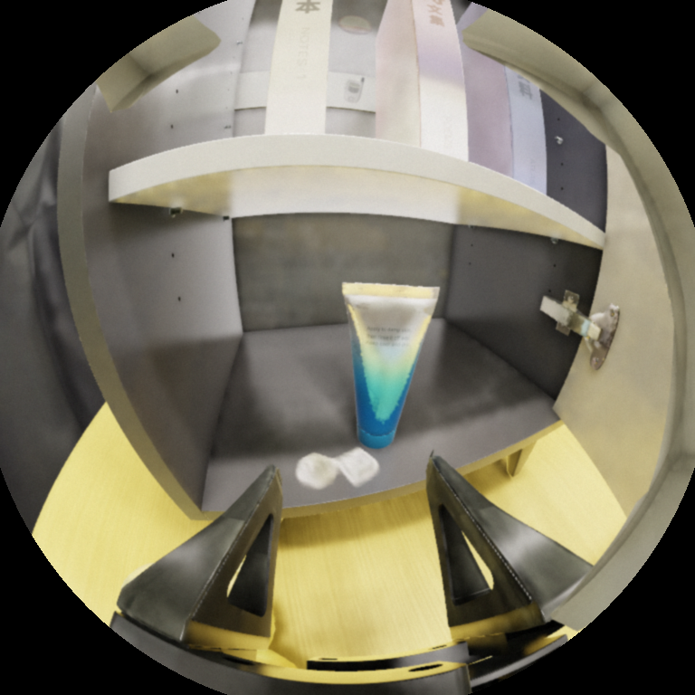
Question: i need the depth for the shelf at <350, 180>
Report lengths in cm. Round it. Digits only.
Answer: 11

Question: Please report the distance between the lens and the spot at pixel <194, 364>. Report lengths in cm. Round it. Digits only.
Answer: 17

Question: What is the Euclidean distance between the shelf at <350, 180> and the spot at pixel <234, 351>? Report lengths in cm. Round it. Digits only.
Answer: 28

Question: Depth of the spot at pixel <246, 155> from the viewer? Report lengths in cm. Round it. Digits only.
Answer: 7

Question: What distance separates the spot at pixel <198, 537> from the spot at pixel <164, 482>? Report lengths in cm. Round it. Digits only.
Answer: 10

Question: In terms of distance from the camera, by what margin does the spot at pixel <234, 351> exceed the spot at pixel <216, 426>? Report lengths in cm. Round it. Digits only.
Answer: 12

